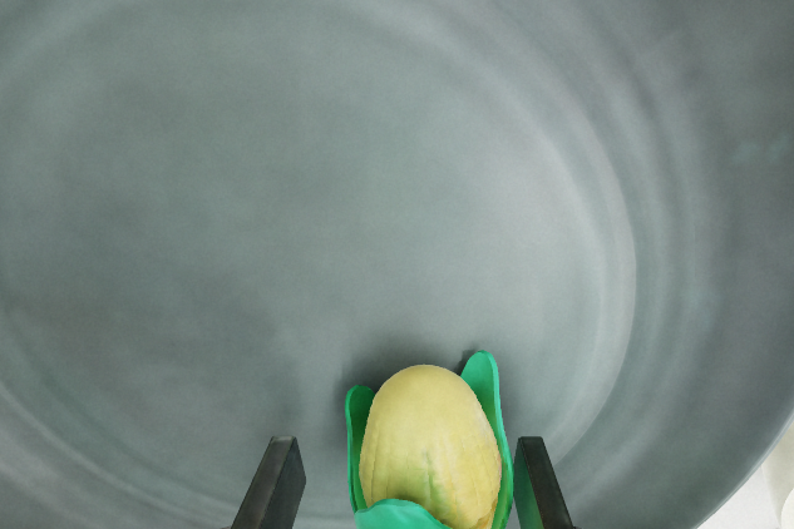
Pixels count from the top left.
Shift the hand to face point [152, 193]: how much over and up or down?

6.2 centimeters to the left and 7.5 centimeters up, roughly.

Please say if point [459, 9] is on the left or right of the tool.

Right, no doubt.

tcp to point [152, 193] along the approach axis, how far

Still 1.1 centimeters.

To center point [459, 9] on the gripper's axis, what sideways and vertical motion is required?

Aligning the claw with point [459, 9] in gripper coordinates takes 1.2 centimeters to the right and 11.0 centimeters up.

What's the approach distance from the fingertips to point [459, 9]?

0.9 centimeters from the fingertips.

